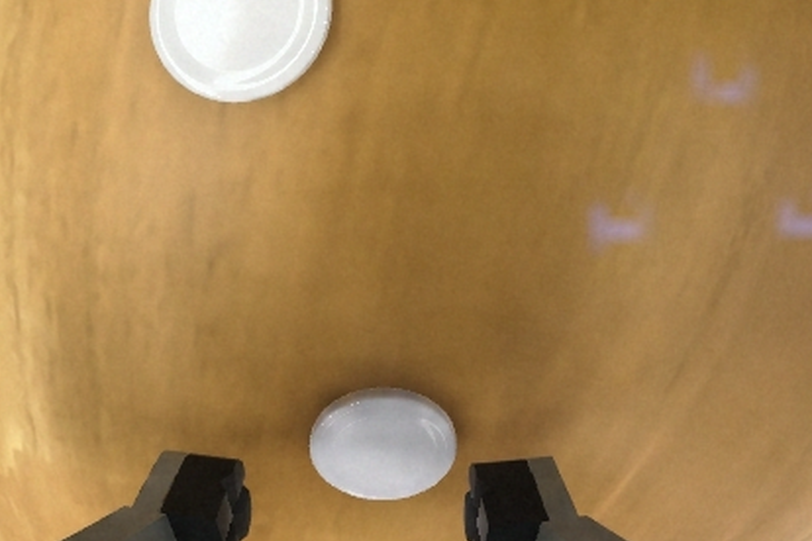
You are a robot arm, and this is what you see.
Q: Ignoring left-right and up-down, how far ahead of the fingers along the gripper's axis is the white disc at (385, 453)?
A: roughly 0.9 centimeters
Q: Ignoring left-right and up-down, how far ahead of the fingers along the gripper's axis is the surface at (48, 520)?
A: roughly 1.4 centimeters
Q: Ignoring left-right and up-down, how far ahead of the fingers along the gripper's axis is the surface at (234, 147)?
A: roughly 1.2 centimeters
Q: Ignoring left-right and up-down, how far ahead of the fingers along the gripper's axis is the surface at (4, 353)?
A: roughly 1.2 centimeters
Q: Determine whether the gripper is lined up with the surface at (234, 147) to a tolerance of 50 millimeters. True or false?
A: false
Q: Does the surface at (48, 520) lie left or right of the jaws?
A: left
